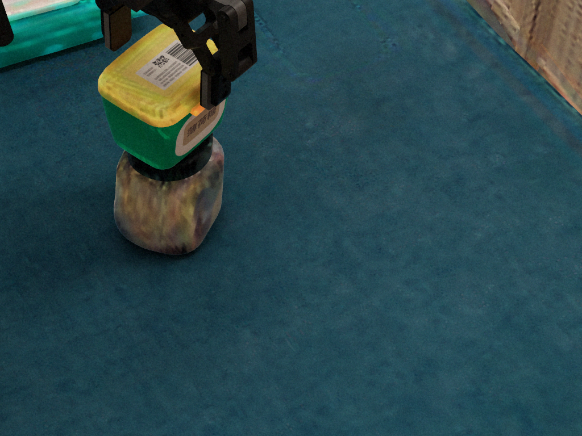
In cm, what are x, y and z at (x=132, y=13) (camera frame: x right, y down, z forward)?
(-14.3, -18.4, 129.5)

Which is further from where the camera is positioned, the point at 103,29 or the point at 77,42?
the point at 77,42

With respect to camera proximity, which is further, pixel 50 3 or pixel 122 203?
pixel 50 3

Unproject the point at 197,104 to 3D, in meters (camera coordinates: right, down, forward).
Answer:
(-0.068, -0.082, 1.037)

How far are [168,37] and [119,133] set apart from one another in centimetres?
8.0

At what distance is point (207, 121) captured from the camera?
1.07 m

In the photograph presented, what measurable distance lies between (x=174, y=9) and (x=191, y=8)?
0.040 feet

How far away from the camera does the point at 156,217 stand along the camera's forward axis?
3.656 feet

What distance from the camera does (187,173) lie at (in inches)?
42.83

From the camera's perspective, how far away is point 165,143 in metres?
1.04

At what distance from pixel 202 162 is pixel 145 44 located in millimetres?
100

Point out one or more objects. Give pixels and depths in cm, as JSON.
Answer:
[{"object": "jar", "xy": [146, 219], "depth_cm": 112.0}]

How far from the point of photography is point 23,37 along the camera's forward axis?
1.25m

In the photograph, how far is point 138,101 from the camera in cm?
102.2

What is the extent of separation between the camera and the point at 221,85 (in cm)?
101.2

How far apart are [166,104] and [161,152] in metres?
0.04

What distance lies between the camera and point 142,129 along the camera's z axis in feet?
3.41

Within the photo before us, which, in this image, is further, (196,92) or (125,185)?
(125,185)
